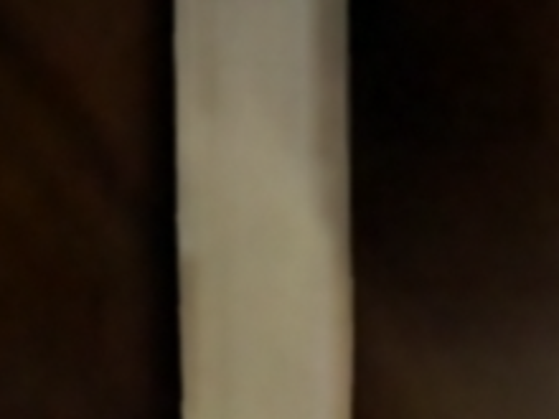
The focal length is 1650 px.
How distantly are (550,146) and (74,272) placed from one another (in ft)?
0.108

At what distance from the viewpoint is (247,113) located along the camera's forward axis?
0.100 meters

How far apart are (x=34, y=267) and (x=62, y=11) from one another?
0.75 inches

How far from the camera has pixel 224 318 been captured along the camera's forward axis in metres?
0.106

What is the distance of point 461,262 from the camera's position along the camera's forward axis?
4.39 inches

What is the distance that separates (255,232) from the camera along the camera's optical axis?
104 millimetres

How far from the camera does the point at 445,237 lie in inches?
4.35

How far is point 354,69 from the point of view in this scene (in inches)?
4.11

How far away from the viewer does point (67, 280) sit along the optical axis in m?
0.112

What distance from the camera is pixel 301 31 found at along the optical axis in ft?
0.322

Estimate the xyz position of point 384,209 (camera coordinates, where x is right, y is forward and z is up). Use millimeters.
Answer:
(7, 109, 0)

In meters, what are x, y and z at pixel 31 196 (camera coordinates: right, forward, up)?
(-0.016, 0.109, 0.001)

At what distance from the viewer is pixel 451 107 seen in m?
0.106

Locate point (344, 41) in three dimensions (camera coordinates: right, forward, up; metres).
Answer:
(0.004, 0.099, 0.010)
